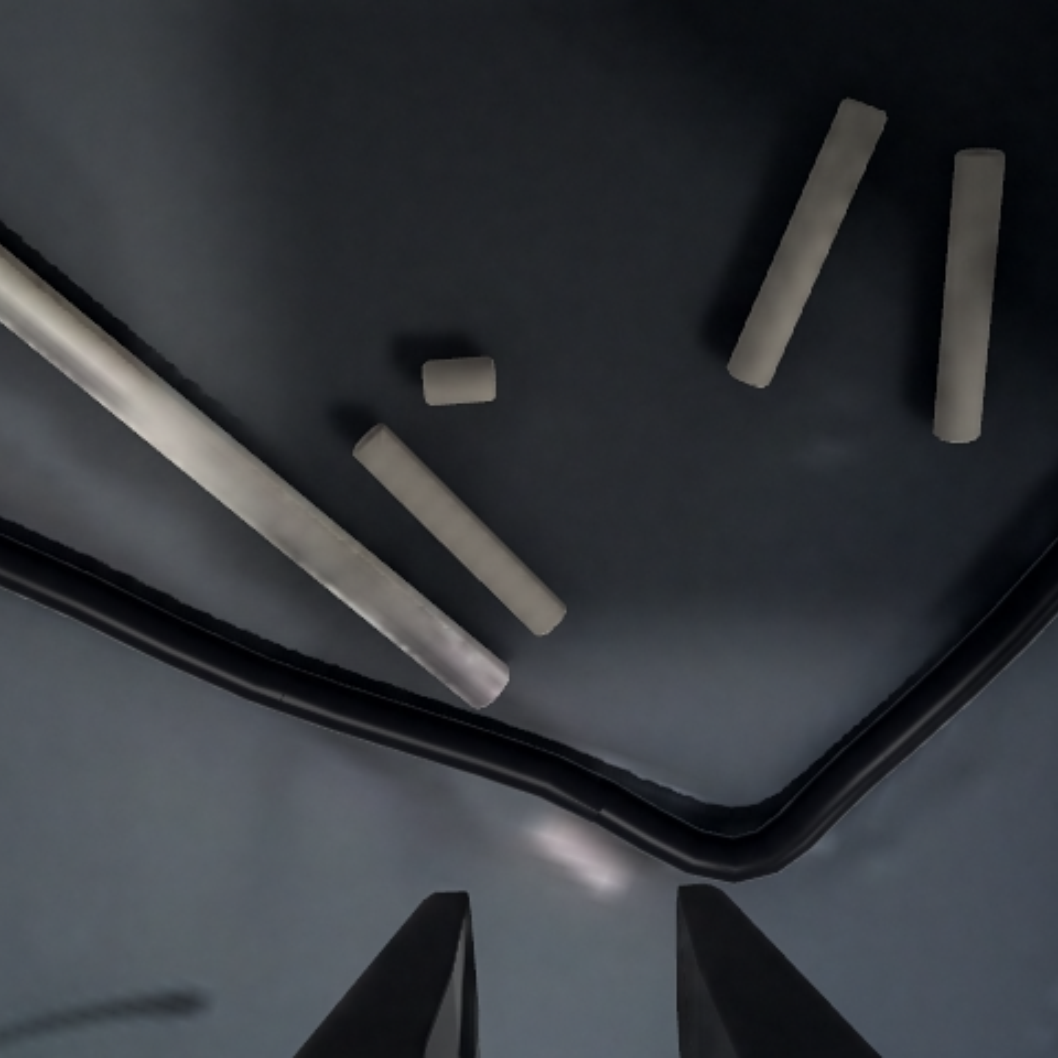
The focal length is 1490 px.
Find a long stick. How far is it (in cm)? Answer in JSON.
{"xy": [311, 527], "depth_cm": 15.2}
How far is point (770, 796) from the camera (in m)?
0.168
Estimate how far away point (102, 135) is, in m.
0.144
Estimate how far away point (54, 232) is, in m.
0.148
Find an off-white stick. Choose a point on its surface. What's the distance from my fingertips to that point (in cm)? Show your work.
Where the fingertips would meet: at (575, 956), depth ≈ 11.2 cm
Off-white stick: at (834, 195), depth ≈ 13.9 cm
Ahead = object depth - fingertip depth = 13.9 - 11.2 = 2.7 cm
Right of the fingertips ≈ 2.6 cm
Down from the fingertips ≈ -6.3 cm
Total distance = √(ahead² + right² + down²) = √(2.7² + 2.6² + (-6.3)²) = 7.3 cm
